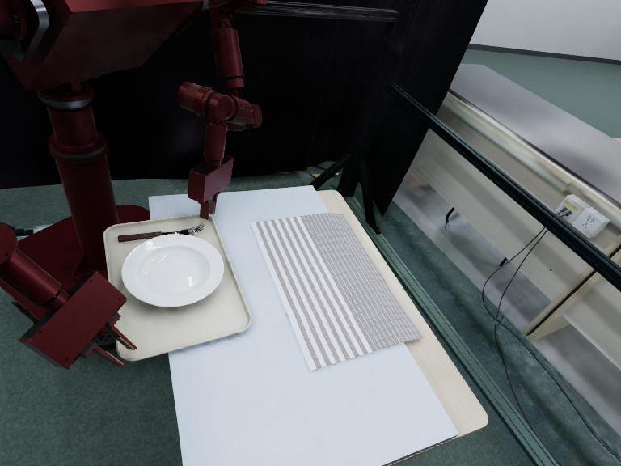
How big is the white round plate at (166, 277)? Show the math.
Real size ≈ 21.2 cm
Edge pixels: (122, 270), (223, 270)
Size in the image = 223 - 122 = 101 px
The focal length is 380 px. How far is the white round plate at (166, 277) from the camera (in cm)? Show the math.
Distance from the camera = focal length × real size / size in the image = 380 × 21.2 / 101 = 79.8 cm
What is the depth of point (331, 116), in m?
2.351
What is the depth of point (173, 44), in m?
1.705
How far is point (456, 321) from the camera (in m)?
1.808
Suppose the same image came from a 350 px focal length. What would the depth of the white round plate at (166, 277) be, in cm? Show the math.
Distance from the camera = focal length × real size / size in the image = 350 × 21.2 / 101 = 73.5 cm
